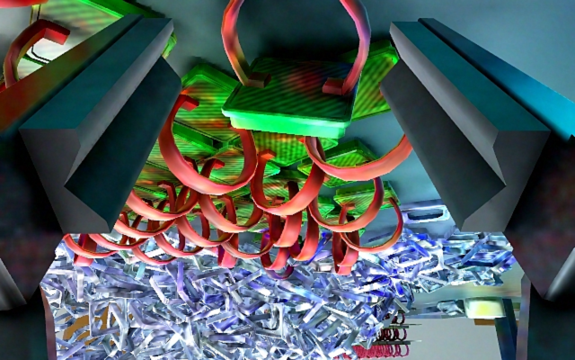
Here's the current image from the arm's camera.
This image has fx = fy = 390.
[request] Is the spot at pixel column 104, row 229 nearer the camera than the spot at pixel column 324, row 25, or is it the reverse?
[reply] Between the spot at pixel column 104, row 229 and the spot at pixel column 324, row 25, the one closer to the camera is the spot at pixel column 104, row 229.
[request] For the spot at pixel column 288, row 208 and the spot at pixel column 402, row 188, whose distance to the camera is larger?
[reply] Comparing the spot at pixel column 402, row 188 and the spot at pixel column 288, row 208, the more distant object is the spot at pixel column 402, row 188.
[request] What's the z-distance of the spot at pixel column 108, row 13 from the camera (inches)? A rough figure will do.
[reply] The image puts the spot at pixel column 108, row 13 at a depth of 5 inches.
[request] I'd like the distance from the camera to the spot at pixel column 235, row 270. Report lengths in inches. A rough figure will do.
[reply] The distance from the camera to the spot at pixel column 235, row 270 is 17 inches.
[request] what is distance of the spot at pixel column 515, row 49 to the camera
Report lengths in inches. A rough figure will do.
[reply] The spot at pixel column 515, row 49 sits 6 inches from the camera.
